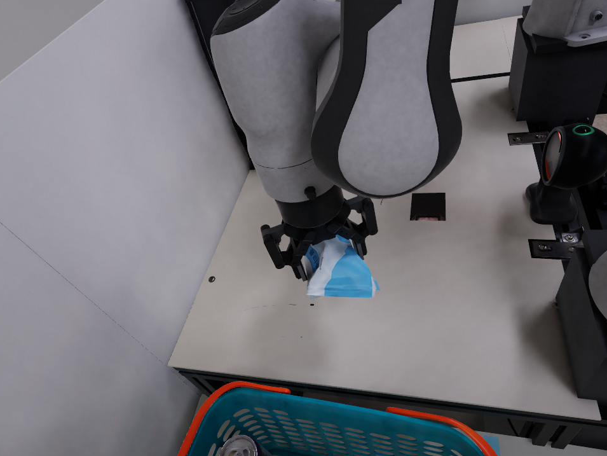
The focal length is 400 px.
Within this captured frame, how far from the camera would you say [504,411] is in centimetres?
52.6

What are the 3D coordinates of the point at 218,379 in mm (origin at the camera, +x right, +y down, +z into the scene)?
(-139, 248, 660)

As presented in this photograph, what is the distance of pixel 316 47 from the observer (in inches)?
12.37

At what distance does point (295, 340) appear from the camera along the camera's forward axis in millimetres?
631

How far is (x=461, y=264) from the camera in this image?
0.651 meters

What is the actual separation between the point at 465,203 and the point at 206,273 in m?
0.498

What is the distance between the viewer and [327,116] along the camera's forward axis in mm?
253

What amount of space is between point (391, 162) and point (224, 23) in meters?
0.166

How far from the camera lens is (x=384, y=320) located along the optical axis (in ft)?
2.024

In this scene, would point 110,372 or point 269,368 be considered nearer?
point 110,372

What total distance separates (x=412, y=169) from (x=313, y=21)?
0.459ft

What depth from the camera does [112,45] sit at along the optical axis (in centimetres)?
54.5

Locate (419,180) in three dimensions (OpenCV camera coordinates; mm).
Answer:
(78, -31, 269)

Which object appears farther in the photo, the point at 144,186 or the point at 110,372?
the point at 144,186

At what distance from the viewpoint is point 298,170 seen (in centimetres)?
37.2

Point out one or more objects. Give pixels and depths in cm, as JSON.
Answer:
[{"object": "teal basket", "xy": [387, 423], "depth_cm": 47.6}, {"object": "round black barcode scanner", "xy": [584, 164], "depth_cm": 55.9}]

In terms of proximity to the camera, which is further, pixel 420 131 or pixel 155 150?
pixel 155 150

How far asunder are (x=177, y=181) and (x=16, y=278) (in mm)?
310
